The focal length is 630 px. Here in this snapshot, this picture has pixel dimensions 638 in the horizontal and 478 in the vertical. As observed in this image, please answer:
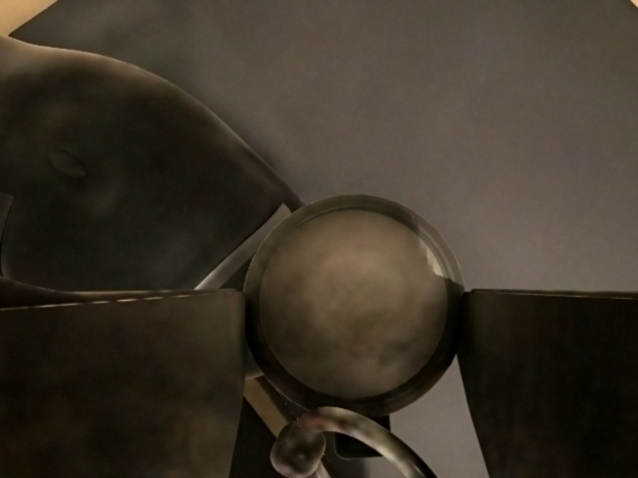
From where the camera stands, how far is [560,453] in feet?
0.205

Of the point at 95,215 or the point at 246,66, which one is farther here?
the point at 246,66

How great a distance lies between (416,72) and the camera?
0.589ft

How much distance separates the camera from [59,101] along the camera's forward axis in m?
0.140

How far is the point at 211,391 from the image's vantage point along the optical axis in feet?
0.239

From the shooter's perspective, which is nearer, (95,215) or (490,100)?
(95,215)

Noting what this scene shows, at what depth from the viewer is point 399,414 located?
0.530 feet

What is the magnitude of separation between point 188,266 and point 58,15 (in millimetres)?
101

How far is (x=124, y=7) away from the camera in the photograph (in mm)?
187

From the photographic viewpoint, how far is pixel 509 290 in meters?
0.079

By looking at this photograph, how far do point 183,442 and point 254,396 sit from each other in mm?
122

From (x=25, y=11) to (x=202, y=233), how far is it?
0.124 meters

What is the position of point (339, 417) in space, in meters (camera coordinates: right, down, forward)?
(0.003, 0.024, 0.084)

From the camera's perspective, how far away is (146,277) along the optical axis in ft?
0.438

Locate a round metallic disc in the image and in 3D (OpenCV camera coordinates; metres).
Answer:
(346,282), at (0.004, 0.007, 0.097)

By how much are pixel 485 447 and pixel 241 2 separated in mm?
147

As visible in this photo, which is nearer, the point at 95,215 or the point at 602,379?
the point at 602,379

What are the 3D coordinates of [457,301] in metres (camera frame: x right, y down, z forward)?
(0.022, 0.010, 0.099)
